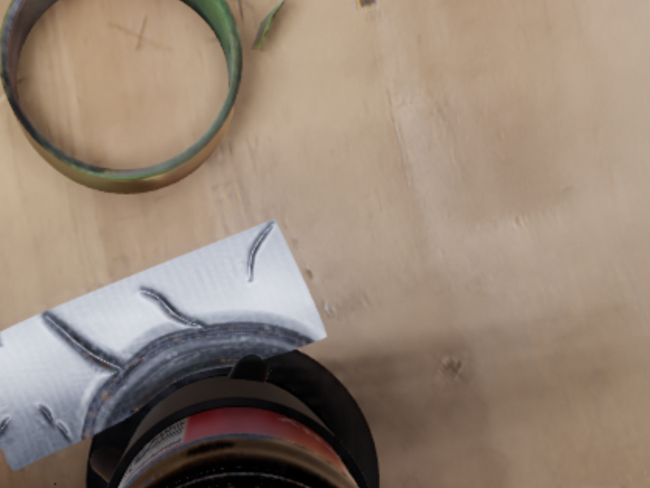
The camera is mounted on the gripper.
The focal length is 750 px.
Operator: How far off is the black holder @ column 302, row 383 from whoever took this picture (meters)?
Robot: 0.27 m
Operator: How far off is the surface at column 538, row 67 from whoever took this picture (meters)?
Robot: 0.29 m
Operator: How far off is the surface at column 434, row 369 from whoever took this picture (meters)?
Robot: 0.28 m
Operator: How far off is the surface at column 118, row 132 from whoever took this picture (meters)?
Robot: 0.27 m
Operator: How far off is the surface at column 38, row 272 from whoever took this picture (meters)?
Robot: 0.26 m
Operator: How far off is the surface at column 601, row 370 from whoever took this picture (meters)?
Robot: 0.29 m
